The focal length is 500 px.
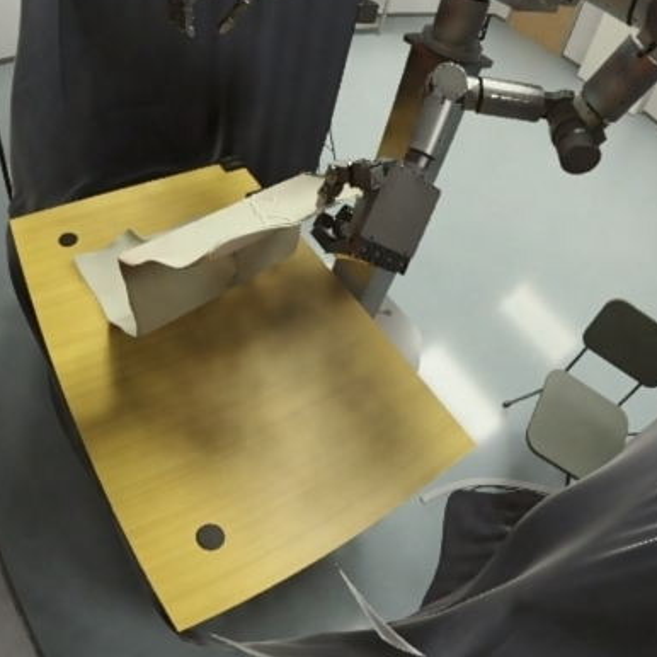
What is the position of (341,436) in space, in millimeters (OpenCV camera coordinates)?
(33, 250, 1148)

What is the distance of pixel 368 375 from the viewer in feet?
4.136

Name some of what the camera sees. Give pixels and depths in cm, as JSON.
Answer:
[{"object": "wrinkled cloth", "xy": [254, 237], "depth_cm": 70.7}]

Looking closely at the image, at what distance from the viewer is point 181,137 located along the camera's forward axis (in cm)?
184.3

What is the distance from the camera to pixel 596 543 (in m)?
0.755

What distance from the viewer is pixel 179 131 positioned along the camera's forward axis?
71.90 inches

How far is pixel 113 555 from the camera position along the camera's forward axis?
59.03 inches

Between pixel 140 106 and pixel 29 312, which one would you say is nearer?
pixel 29 312

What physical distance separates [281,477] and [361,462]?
18.4 cm

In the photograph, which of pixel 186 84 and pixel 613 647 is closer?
pixel 613 647

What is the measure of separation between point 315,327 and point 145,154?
44.14 inches

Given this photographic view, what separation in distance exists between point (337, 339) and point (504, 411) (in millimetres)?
1265

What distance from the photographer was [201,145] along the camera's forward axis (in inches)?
75.76

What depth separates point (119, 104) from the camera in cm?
167.5

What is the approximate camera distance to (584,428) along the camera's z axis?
1681mm

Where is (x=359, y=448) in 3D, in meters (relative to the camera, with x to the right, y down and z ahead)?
(0.075, 0.277, 1.142)

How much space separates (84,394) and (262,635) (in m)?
1.049

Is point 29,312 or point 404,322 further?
point 404,322
